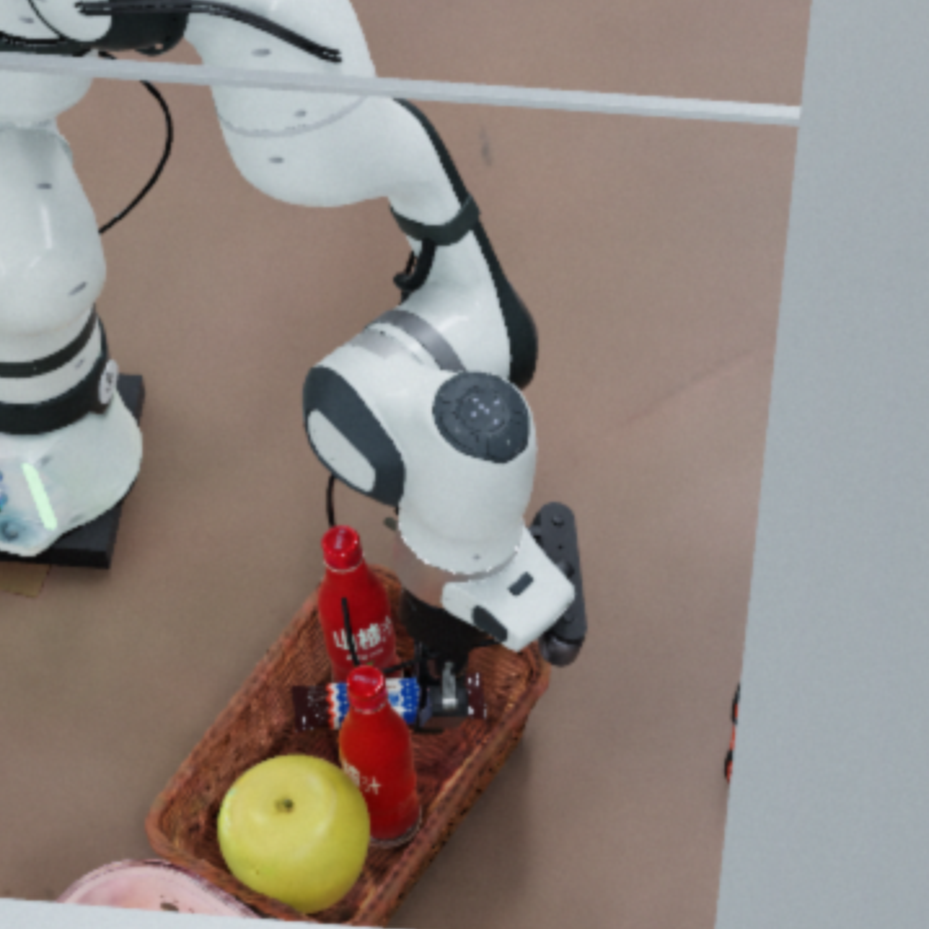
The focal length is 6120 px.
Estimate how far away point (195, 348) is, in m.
4.75
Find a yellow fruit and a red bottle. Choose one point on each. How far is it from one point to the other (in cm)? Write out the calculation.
Yellow fruit: at (301, 855), depth ≈ 434.6 cm
Red bottle: at (381, 756), depth ≈ 435.8 cm
Offset across the image ≈ 9.0 cm
Depth offset = 435.8 − 434.6 = 1.2 cm
Distance = √(offset across the image² + depth offset²) = √(9.0² + 1.2²) = 9.1 cm
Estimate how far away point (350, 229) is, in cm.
480.2
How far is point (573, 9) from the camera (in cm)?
490.4
